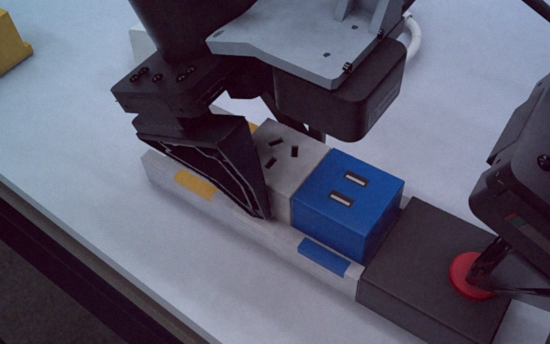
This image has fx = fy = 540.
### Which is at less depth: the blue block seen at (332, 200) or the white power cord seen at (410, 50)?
The blue block

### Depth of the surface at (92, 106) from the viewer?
Roughly 41.8 centimetres

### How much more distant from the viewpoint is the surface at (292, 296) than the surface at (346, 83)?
Roughly 10.8 centimetres

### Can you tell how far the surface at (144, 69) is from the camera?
Roughly 26.0 centimetres

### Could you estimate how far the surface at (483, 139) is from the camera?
Roughly 37.7 centimetres

